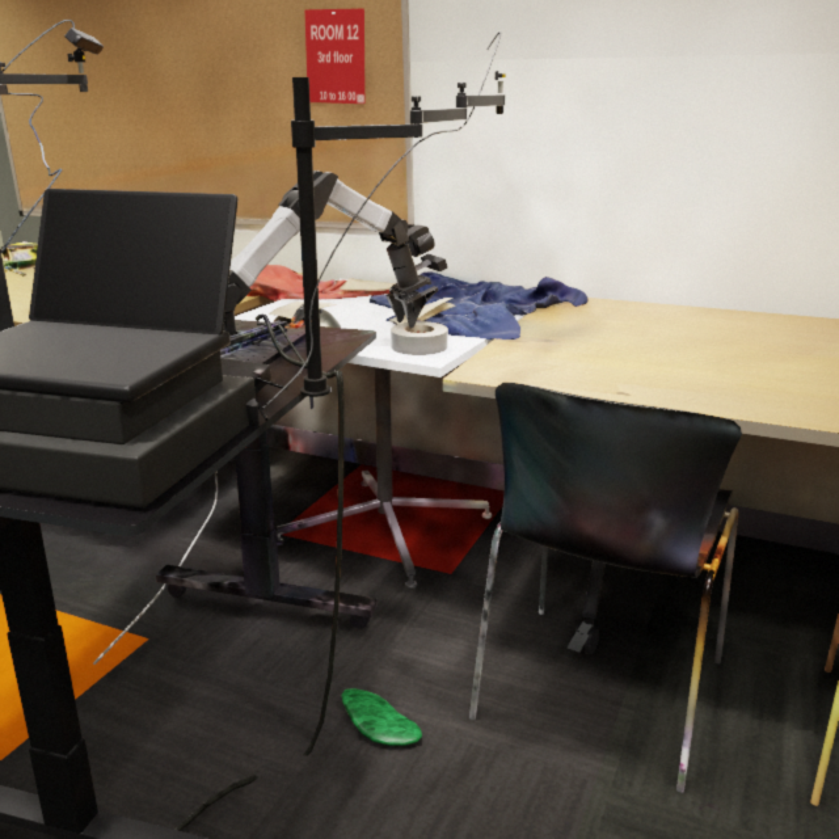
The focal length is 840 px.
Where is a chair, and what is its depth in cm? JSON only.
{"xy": [616, 487], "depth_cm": 158.4}
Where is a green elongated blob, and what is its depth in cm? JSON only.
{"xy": [362, 704], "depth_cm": 192.6}
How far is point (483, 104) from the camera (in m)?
1.811
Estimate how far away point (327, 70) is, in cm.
273.5
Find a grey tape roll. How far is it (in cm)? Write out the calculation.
Pixel: (412, 342)
Opposite edges: (390, 338), (448, 338)
Apparent size = 448 − 390 = 58 px
Real size ≈ 14.5 cm
Distance = focal length × real size / apparent size = 840 × 14.5 / 58 = 210.0 cm
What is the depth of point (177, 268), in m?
1.396
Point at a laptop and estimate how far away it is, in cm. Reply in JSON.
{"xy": [160, 277], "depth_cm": 140.3}
